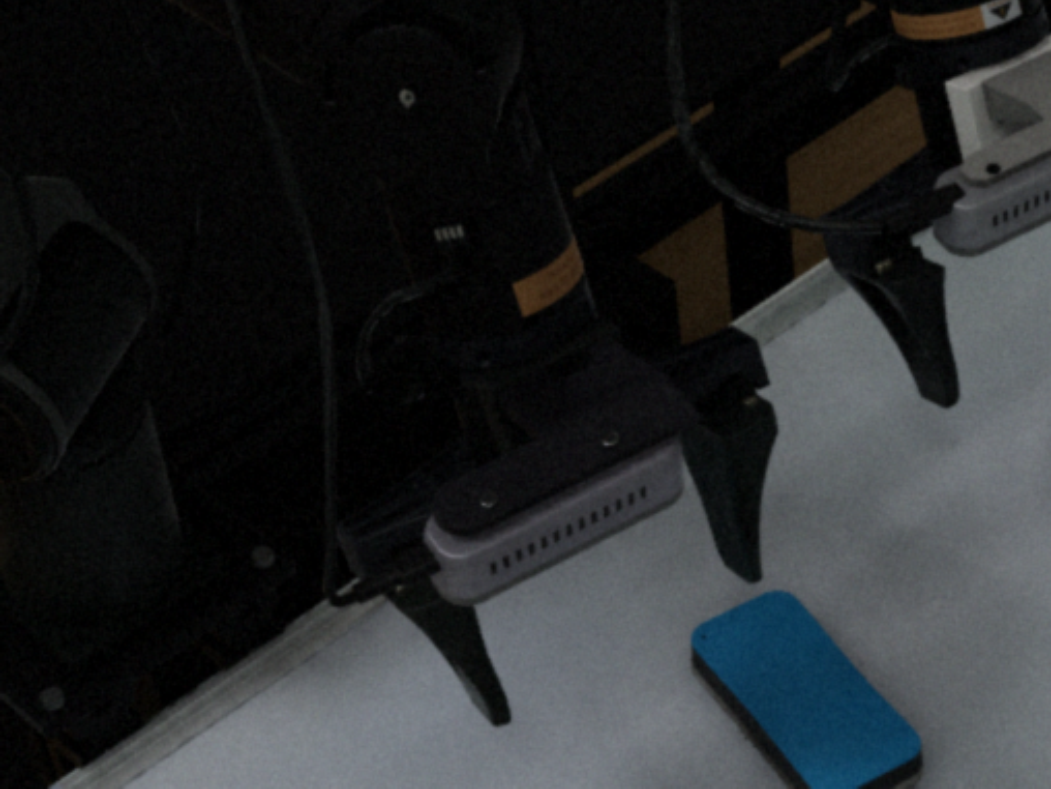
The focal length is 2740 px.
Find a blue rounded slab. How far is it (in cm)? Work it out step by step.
Position in the image: (822, 727)
Opposite edges: (757, 749), (852, 664)
Apparent size = sqrt((852 - 757)^2 + (749 - 664)^2) = 127 px
Real size: about 5.1 cm
Distance from the camera = focal length * real size / apparent size = 2740 * 5.1 / 127 = 110.0 cm
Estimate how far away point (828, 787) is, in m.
1.047
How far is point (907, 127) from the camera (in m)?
2.690
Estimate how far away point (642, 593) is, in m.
1.156
